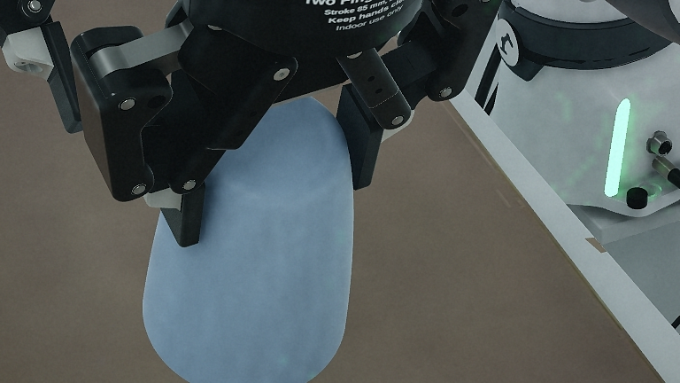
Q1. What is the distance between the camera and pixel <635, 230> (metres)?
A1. Approximately 1.40 m.

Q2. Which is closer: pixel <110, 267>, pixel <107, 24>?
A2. That's pixel <110, 267>.

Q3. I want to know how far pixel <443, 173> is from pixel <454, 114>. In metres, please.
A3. Roughly 0.07 m.

